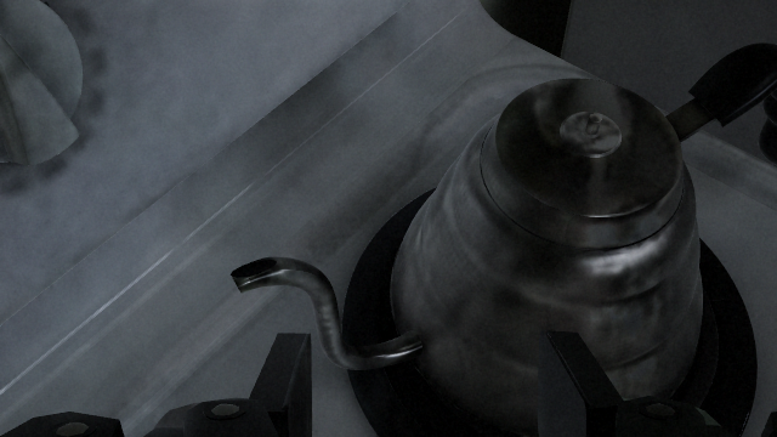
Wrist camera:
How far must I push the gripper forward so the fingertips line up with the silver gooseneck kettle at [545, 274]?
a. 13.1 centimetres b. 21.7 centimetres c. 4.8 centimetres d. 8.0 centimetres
a
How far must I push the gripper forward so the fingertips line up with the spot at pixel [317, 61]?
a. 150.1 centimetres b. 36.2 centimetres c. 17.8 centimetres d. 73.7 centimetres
c
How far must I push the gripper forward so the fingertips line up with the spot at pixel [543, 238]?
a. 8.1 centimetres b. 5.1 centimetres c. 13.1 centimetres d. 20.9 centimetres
c
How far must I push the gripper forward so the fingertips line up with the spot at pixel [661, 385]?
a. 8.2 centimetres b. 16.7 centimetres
b
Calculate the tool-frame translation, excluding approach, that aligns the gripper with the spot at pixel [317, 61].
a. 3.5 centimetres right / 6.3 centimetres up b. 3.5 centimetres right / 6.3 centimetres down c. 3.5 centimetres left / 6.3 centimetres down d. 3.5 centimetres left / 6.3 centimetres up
d
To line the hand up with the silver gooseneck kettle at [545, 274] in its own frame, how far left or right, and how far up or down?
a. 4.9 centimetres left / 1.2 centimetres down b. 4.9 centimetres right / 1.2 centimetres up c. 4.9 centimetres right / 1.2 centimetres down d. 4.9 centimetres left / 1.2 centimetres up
c
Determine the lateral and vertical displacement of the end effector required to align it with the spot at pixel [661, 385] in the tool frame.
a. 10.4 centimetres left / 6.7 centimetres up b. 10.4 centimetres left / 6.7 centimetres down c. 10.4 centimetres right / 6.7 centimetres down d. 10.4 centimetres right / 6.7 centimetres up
c
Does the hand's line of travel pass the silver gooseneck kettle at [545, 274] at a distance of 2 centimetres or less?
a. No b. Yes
a
